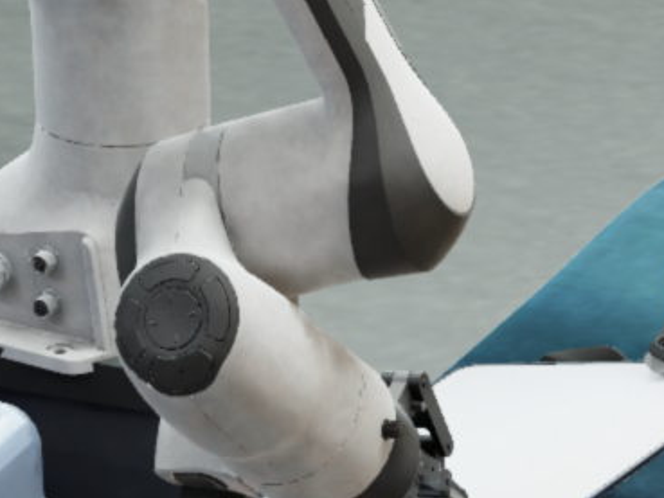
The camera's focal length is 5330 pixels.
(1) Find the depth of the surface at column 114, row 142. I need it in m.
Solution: 3.34
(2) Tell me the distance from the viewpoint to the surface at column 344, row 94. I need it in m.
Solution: 2.70
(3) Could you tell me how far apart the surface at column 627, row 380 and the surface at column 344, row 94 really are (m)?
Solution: 0.52
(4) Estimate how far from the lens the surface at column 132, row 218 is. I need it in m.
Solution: 2.75
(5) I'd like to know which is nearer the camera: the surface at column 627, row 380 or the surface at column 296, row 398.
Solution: surface at column 296, row 398
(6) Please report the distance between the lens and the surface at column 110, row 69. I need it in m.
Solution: 3.31
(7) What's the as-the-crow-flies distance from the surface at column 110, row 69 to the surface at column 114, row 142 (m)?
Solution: 0.05
